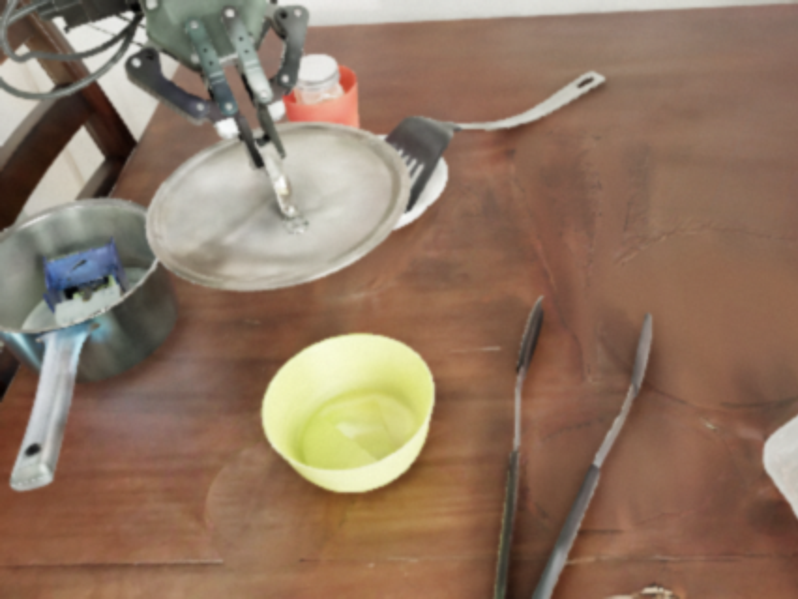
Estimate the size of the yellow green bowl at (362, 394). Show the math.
Actual size ≈ 11.7 cm
Edges: (262, 413), (430, 413)
Size in pixels = 430 − 262 = 168 px
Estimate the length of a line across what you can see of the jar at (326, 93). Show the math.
Actual size ≈ 4.6 cm
Edges: (296, 96), (344, 92)
Size in pixels = √((344 − 296)² + (96 − 92)²) = 48 px
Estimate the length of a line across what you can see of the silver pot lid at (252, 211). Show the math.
Actual size ≈ 19.0 cm
Edges: (148, 238), (407, 173)
Size in pixels = √((407 − 148)² + (238 − 173)²) = 267 px
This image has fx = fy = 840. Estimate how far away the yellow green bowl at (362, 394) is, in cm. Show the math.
Distance = focal length × actual size / size in pixels = 840 × 11.7 / 168 = 58.5 cm
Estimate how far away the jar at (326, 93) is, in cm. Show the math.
Distance = focal length × actual size / size in pixels = 840 × 4.6 / 48 = 80.5 cm
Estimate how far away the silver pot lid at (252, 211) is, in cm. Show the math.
Distance = focal length × actual size / size in pixels = 840 × 19.0 / 267 = 59.8 cm
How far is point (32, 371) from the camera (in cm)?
65.9
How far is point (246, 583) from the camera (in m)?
0.543
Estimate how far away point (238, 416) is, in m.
0.639
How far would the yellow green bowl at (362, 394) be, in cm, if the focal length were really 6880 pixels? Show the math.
Distance = focal length × actual size / size in pixels = 6880 × 11.7 / 168 = 479.1 cm
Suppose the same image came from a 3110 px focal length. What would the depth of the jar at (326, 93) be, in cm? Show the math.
Distance = focal length × actual size / size in pixels = 3110 × 4.6 / 48 = 298.0 cm
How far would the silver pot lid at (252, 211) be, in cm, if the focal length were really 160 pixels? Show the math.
Distance = focal length × actual size / size in pixels = 160 × 19.0 / 267 = 11.4 cm
